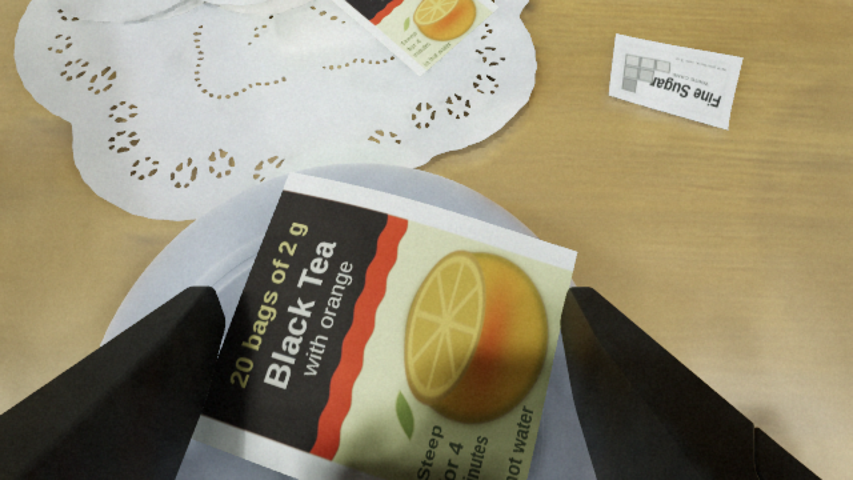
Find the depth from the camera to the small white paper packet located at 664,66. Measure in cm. The small white paper packet located at 664,66 sits about 21.1 cm away.
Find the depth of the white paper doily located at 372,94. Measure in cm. The white paper doily located at 372,94 sits about 20.7 cm away.
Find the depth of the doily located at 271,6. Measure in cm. The doily located at 271,6 sits about 22.0 cm away.
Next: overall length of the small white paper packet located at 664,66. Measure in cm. 5.6 cm end to end.
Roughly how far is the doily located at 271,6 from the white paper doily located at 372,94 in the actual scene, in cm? Roughly 6.9 cm.
